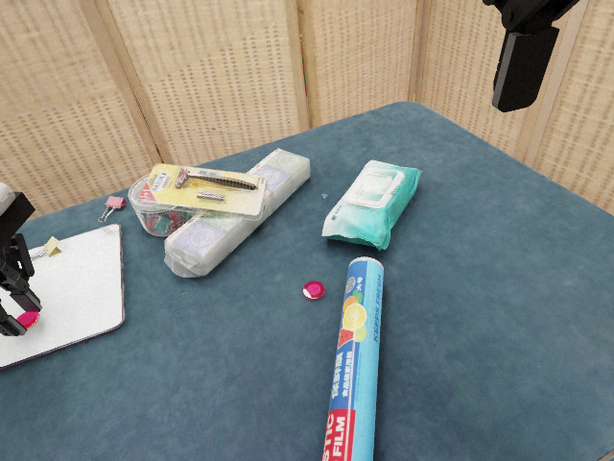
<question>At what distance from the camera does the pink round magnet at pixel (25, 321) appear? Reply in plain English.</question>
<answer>Maybe 0.494 meters.</answer>
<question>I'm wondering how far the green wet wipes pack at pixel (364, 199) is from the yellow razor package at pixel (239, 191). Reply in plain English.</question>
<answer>roughly 0.196 meters</answer>
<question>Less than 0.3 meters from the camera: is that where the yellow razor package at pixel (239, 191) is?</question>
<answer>Nope</answer>
